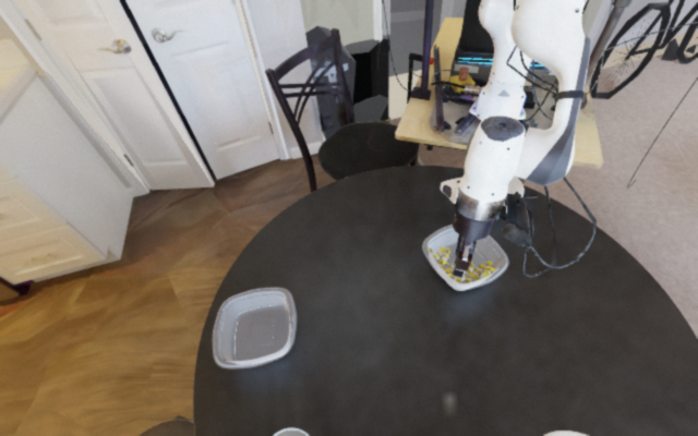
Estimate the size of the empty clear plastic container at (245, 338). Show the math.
True span ≈ 18.0 cm
Opposite edges: (212, 330), (296, 325)
Span in pixels = √((296 - 212)² + (330 - 325)²) = 84 px
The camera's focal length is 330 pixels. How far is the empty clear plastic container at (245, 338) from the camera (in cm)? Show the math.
Distance = focal length · true span / span in pixels = 330 · 18.0 / 84 = 70.7 cm
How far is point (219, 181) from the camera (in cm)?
230.9
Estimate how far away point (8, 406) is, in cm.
141.4
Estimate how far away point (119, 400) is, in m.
1.390
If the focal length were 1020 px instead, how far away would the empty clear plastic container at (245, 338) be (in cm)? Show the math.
Distance = focal length · true span / span in pixels = 1020 · 18.0 / 84 = 218.6 cm
